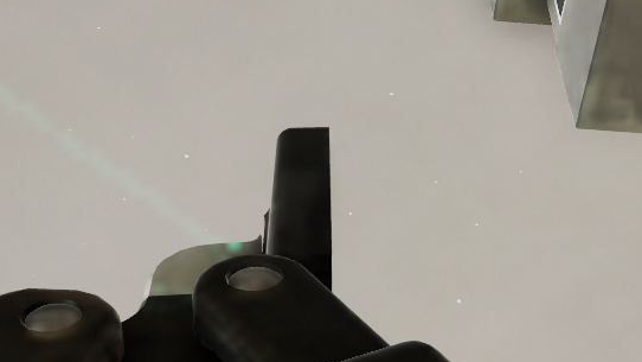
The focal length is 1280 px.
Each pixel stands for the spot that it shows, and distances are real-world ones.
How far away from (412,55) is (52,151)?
9.3 centimetres

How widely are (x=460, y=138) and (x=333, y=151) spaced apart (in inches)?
1.24

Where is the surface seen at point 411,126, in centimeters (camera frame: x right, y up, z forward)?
(2.2, 1.3, 31.2)

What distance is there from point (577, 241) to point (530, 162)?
0.098 ft

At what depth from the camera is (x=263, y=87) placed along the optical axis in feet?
1.00

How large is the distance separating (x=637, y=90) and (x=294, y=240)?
12.0 cm

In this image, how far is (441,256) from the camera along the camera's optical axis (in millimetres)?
338

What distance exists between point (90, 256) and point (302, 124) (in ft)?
0.23

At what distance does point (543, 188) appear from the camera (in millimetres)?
323

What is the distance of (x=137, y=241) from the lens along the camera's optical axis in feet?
1.10

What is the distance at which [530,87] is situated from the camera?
30.5 centimetres

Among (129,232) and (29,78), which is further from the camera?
(129,232)

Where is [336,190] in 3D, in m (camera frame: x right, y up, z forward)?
(0.004, -0.002, 0.324)

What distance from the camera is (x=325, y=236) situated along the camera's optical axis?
13.3cm

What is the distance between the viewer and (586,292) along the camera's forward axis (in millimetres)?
345

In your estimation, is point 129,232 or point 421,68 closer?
point 421,68

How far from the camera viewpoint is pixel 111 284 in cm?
34.4

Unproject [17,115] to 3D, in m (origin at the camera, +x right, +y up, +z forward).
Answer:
(-0.074, 0.016, 0.311)

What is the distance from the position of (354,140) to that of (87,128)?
66 millimetres

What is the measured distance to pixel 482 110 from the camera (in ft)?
1.01

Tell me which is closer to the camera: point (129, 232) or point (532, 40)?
point (532, 40)
